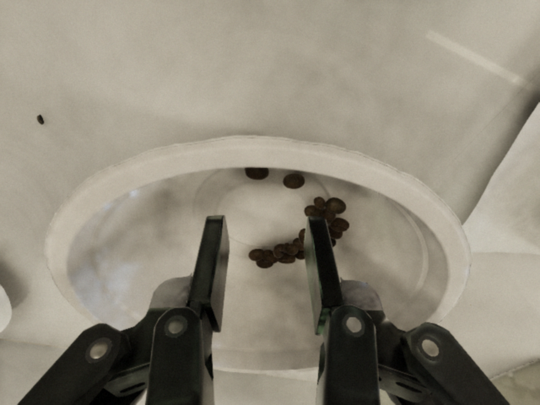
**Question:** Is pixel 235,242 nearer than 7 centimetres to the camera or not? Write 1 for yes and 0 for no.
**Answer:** 0

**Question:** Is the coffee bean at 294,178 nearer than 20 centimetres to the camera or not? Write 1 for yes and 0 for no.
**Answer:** 1

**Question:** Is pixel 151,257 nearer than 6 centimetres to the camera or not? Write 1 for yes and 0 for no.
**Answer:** 0

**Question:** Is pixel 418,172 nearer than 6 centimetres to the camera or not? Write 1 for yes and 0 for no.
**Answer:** 0

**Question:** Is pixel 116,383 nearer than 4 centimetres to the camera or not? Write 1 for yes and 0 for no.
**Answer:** 0

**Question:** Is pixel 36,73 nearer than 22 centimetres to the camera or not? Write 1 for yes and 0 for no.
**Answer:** 1

